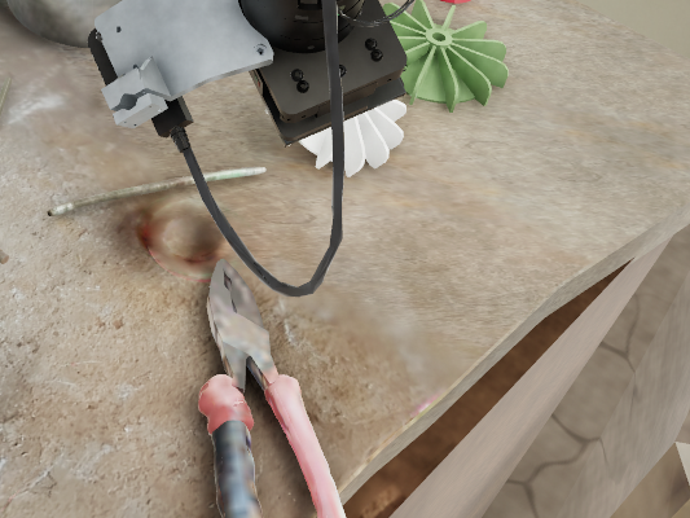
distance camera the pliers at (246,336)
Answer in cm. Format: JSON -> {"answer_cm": 48.2}
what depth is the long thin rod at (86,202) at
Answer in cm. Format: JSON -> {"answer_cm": 53.2}
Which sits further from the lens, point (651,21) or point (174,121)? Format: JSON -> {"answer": "point (651,21)"}
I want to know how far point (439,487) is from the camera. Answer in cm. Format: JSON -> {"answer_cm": 58.5}
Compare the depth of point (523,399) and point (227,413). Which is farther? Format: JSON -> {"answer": "point (523,399)"}
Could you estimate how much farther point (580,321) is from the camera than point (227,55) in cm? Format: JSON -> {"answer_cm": 21.1}
